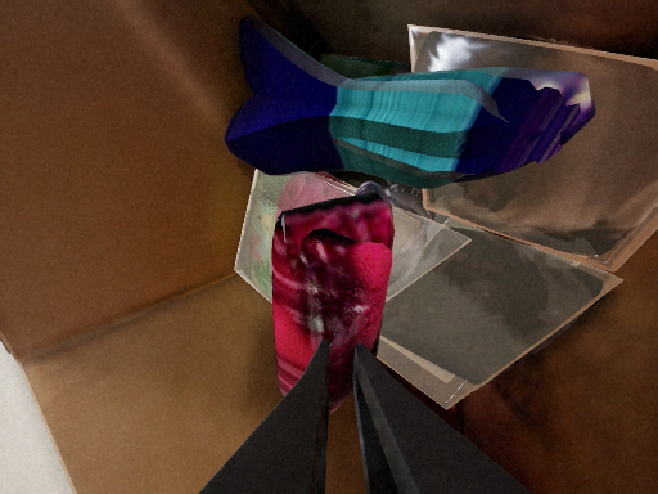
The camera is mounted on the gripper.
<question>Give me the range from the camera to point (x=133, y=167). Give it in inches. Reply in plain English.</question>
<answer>From the viewpoint of this photo, point (x=133, y=167) is 5.9 in away.</answer>
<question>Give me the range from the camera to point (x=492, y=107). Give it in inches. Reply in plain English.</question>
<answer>From the viewpoint of this photo, point (x=492, y=107) is 3.0 in away.</answer>
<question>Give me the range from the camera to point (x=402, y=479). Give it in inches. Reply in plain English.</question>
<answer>From the viewpoint of this photo, point (x=402, y=479) is 1.4 in away.</answer>
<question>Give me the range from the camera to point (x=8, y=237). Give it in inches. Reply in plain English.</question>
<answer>From the viewpoint of this photo, point (x=8, y=237) is 4.7 in away.</answer>
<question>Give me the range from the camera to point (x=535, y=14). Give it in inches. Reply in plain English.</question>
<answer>From the viewpoint of this photo, point (x=535, y=14) is 4.4 in away.</answer>
